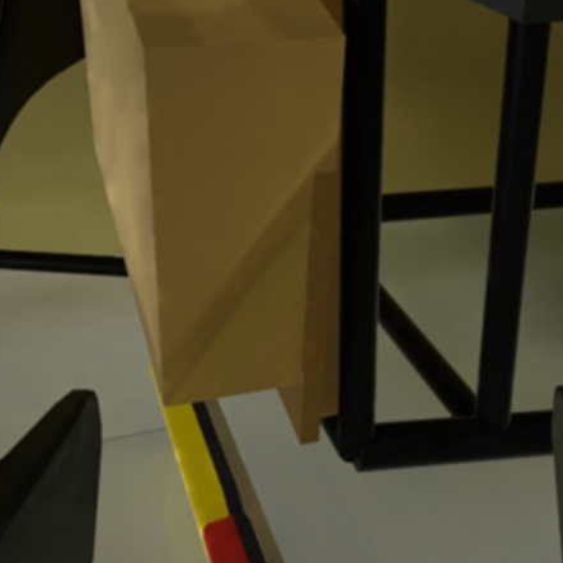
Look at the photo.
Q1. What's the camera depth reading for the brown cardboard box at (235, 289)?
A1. The brown cardboard box at (235, 289) sits about 40.1 centimeters away.

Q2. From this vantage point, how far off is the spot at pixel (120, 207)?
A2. About 49.0 centimeters.

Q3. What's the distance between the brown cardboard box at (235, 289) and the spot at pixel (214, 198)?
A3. Looks like 4.5 centimeters.

